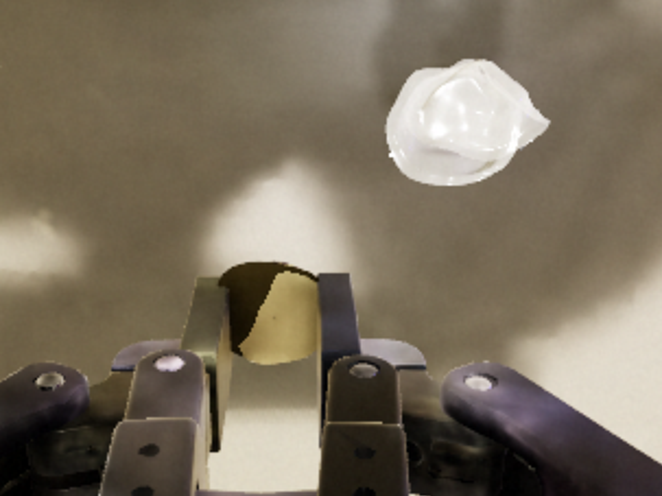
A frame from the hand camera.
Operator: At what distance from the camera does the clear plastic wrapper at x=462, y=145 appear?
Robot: Around 26.0 centimetres.
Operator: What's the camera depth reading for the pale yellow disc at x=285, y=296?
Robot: Around 18.6 centimetres.
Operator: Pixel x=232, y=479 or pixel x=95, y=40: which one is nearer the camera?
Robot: Pixel x=95, y=40.
